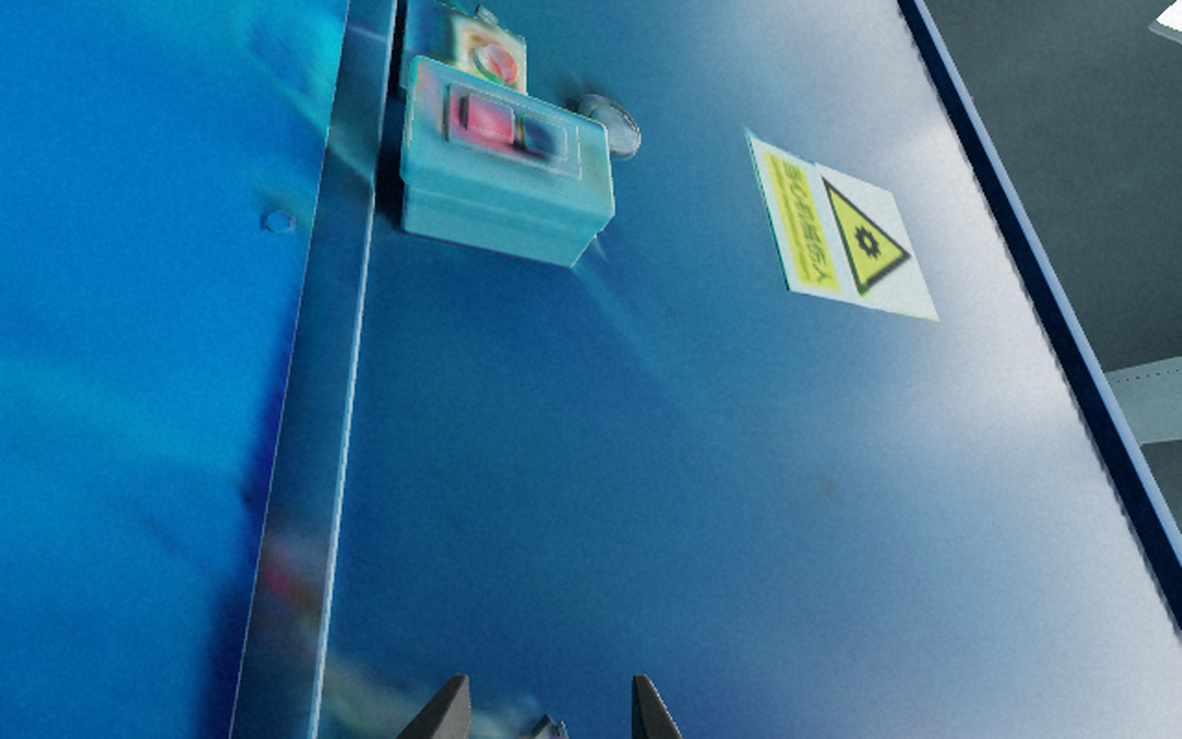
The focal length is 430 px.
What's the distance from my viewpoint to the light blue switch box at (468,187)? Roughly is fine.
That's 0.18 m.
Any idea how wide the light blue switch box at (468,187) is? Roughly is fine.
I'd estimate 0.09 m.
